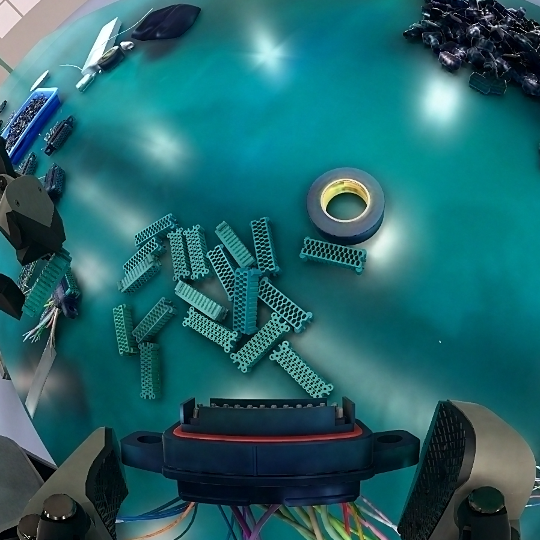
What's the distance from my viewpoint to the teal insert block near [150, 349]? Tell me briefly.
248 mm.

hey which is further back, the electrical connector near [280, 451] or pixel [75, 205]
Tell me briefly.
Probably pixel [75, 205].

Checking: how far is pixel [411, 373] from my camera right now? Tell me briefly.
Maybe 193 mm.

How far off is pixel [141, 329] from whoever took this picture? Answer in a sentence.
I'd estimate 257 mm.

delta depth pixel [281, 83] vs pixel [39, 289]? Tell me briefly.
Around 162 mm deeper.

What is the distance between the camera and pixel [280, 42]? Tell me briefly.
About 344 mm from the camera.

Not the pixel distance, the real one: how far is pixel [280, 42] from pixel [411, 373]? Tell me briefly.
Roughly 442 mm in a straight line.

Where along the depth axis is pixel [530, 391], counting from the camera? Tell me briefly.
155 mm or so.

